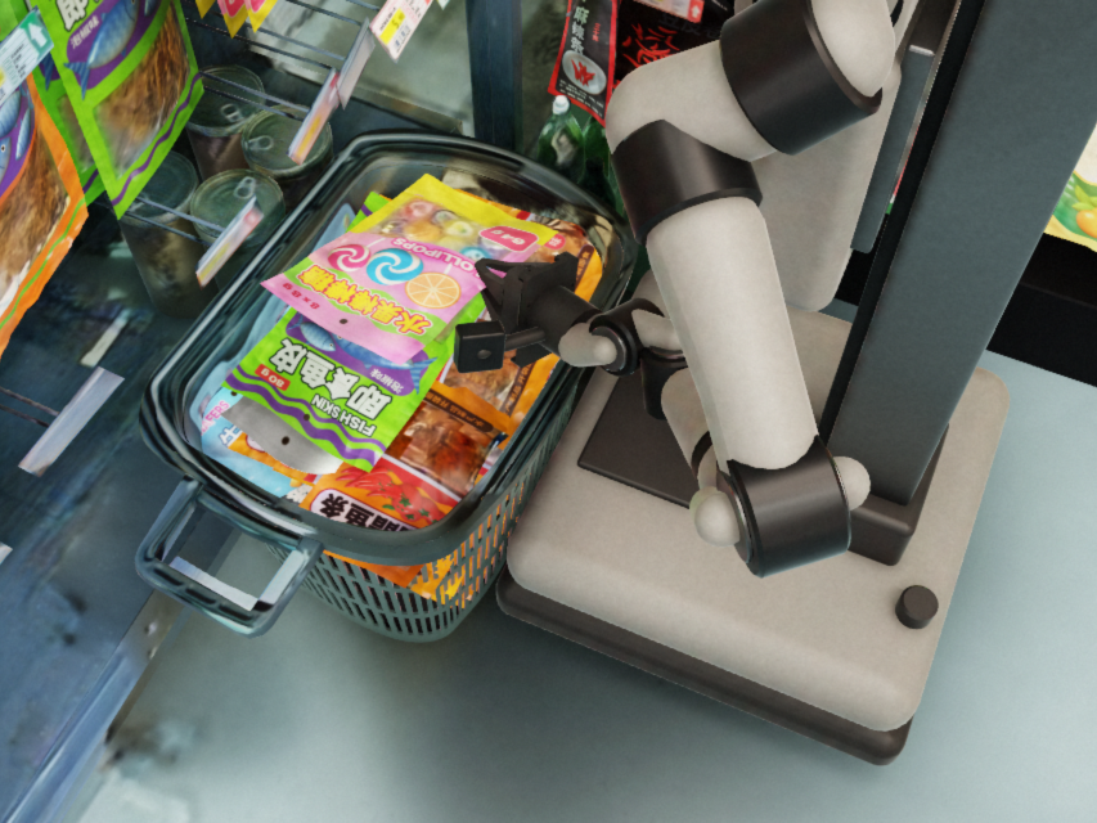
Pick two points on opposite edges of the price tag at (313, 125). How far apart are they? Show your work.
Actual size: about 9.3 cm
Opposite edges: (294, 161), (336, 83)
Apparent size = sqrt((336 - 294)^2 + (161 - 83)^2) = 89 px
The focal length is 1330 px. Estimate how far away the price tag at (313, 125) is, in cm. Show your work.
Distance = focal length * actual size / apparent size = 1330 * 9.3 / 89 = 139.0 cm
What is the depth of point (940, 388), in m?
1.209
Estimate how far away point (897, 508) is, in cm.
138.9
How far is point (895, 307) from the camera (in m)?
1.146
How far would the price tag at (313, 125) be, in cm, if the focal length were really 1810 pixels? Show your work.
Distance = focal length * actual size / apparent size = 1810 * 9.3 / 89 = 189.1 cm
